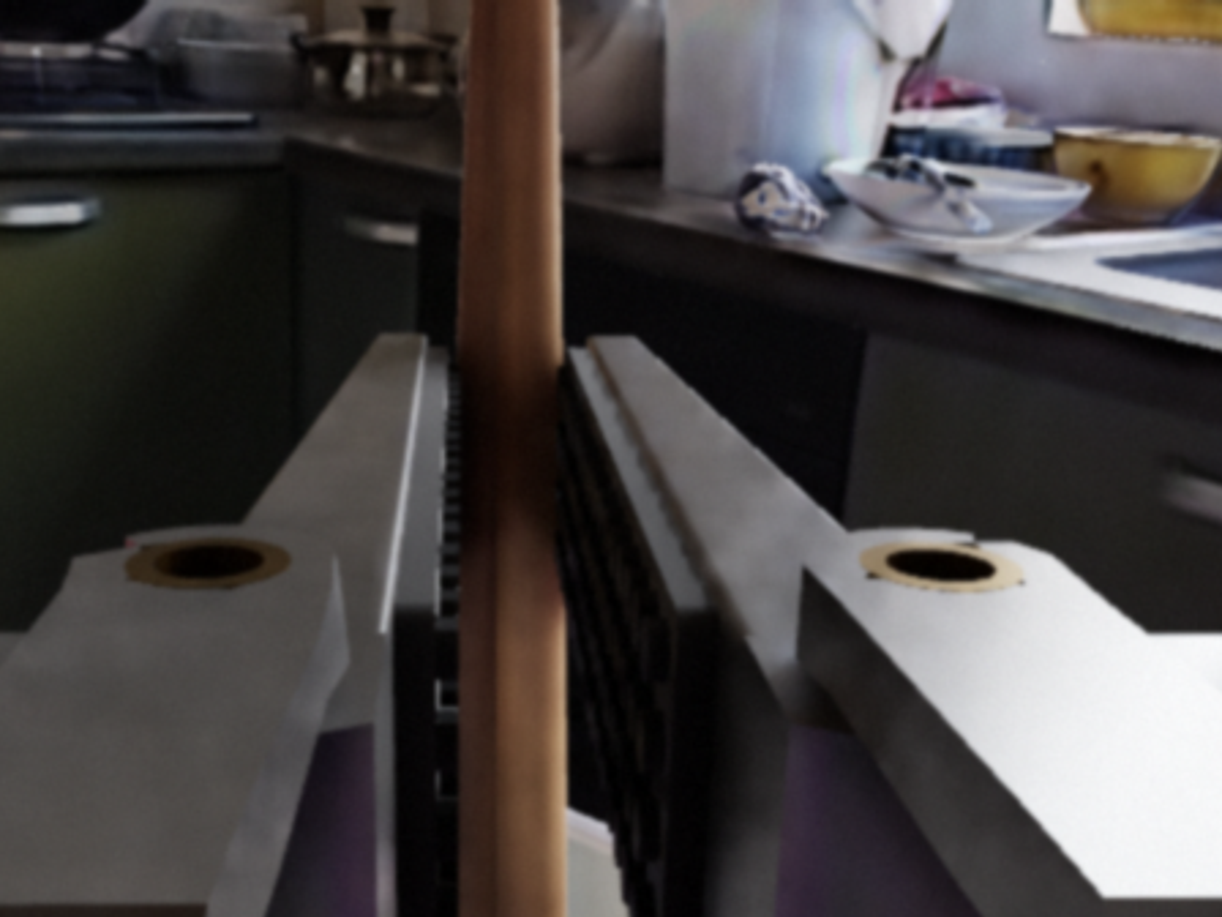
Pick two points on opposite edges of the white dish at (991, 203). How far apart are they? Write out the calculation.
Physical span ≈ 17.3 cm
Opposite edges: (837, 186), (1060, 215)
Apparent span = √((1060 − 837)² + (215 − 186)²) = 225 px
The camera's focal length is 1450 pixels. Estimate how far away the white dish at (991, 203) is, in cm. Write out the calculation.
Distance = focal length × physical span ÷ apparent span = 1450 × 17.3 ÷ 225 = 111.5 cm
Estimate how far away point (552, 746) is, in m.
0.138
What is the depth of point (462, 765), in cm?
13.9
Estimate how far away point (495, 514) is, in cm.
13.4
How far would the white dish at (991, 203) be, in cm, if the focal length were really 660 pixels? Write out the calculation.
Distance = focal length × physical span ÷ apparent span = 660 × 17.3 ÷ 225 = 50.7 cm
